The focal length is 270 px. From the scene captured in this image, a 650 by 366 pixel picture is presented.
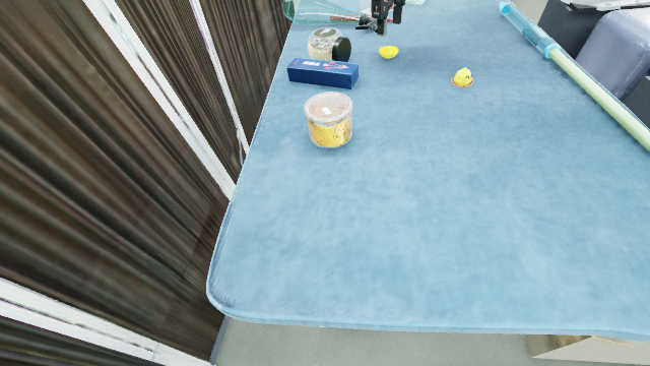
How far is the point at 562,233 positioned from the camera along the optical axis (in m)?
0.359

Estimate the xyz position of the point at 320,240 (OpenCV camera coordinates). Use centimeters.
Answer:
(-0.6, 8.1, 38.6)

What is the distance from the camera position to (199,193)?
2.655 ft

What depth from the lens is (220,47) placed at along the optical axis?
1104 mm

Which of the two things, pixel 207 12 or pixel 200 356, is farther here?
pixel 207 12

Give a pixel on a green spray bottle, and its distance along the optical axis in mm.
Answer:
[304,9], 829 mm

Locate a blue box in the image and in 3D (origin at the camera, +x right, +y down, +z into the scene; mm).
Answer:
(322, 73), at (-6, -247, 622)

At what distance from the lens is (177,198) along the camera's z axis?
726 millimetres

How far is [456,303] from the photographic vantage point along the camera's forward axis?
317 mm

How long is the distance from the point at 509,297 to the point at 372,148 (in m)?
0.292

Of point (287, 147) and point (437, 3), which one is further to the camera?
point (437, 3)

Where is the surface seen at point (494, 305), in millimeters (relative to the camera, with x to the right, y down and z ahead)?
(192, 139, 312)

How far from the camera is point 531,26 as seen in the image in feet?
2.221

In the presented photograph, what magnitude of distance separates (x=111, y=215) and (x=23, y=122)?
20.9 cm

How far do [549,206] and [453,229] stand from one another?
143 mm

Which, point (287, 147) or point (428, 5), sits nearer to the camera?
point (287, 147)

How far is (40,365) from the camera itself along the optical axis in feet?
1.171

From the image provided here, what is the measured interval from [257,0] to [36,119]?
0.961 m

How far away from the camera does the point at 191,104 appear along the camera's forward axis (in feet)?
2.550
